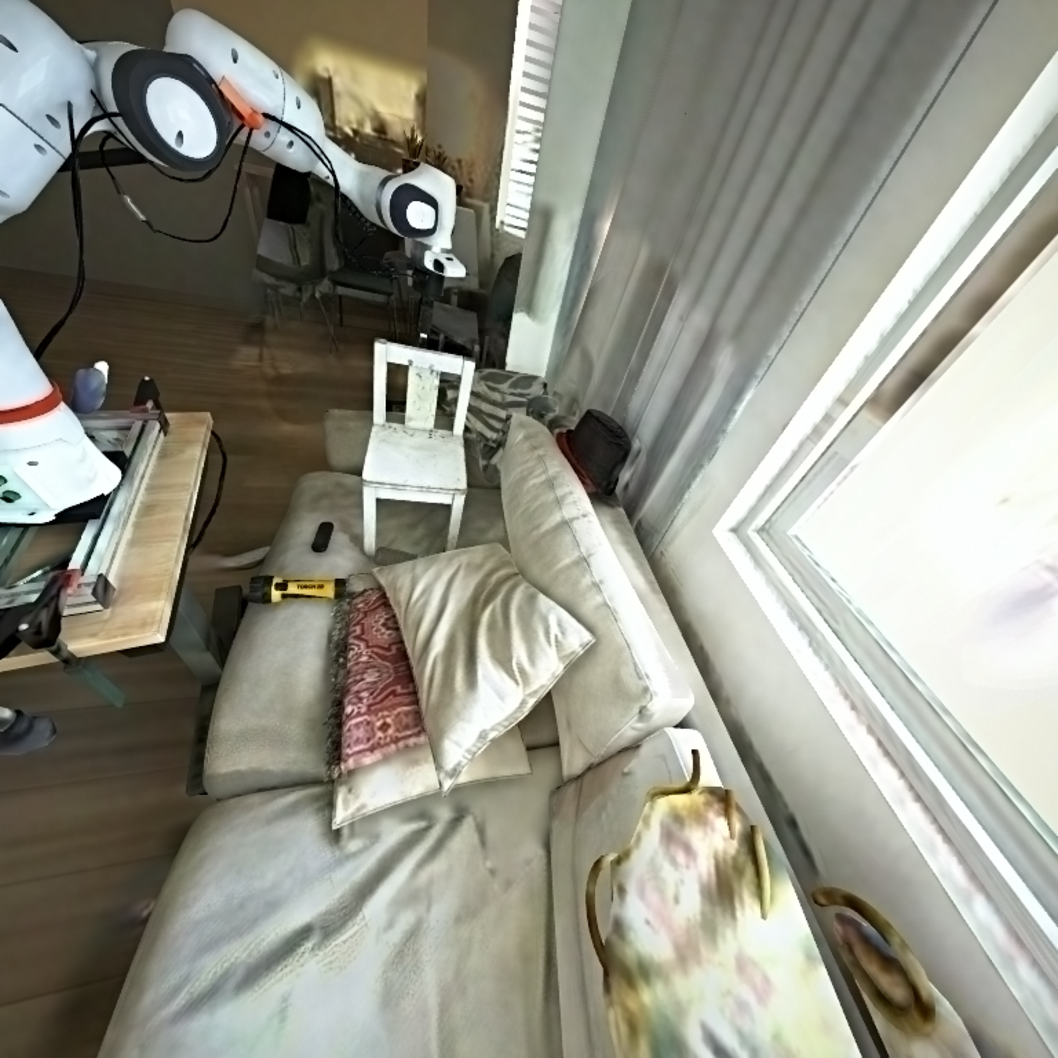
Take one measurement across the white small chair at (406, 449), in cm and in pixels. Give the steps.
True size: about 26.6 cm
Edges: (367, 447), (464, 453)
Size in the image = sqrt((464 - 367)^2 + (453 - 447)^2) = 97 px
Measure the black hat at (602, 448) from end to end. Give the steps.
True size: about 15.8 cm
Edges: (582, 469), (623, 428)
Size in the image = sqrt((623 - 582)^2 + (469 - 428)^2) = 58 px
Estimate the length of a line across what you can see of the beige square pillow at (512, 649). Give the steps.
True size: about 34.5 cm
Edges: (414, 680), (583, 627)
Size in the image = sqrt((583 - 414)^2 + (680 - 627)^2) = 177 px
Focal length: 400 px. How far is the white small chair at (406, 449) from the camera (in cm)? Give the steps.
Depth = focal length * true size / size in the image = 400 * 26.6 / 97 = 109.7 cm
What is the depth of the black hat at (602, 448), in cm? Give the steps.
Depth = focal length * true size / size in the image = 400 * 15.8 / 58 = 109.0 cm
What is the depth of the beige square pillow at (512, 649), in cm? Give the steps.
Depth = focal length * true size / size in the image = 400 * 34.5 / 177 = 78.0 cm
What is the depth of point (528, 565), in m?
0.928
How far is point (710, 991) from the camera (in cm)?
39.4
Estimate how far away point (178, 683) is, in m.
1.187
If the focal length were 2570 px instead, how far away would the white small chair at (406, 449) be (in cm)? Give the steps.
Depth = focal length * true size / size in the image = 2570 * 26.6 / 97 = 704.8 cm
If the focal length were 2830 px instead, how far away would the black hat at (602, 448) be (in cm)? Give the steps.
Depth = focal length * true size / size in the image = 2830 * 15.8 / 58 = 770.9 cm
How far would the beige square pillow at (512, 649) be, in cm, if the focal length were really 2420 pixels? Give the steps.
Depth = focal length * true size / size in the image = 2420 * 34.5 / 177 = 471.7 cm
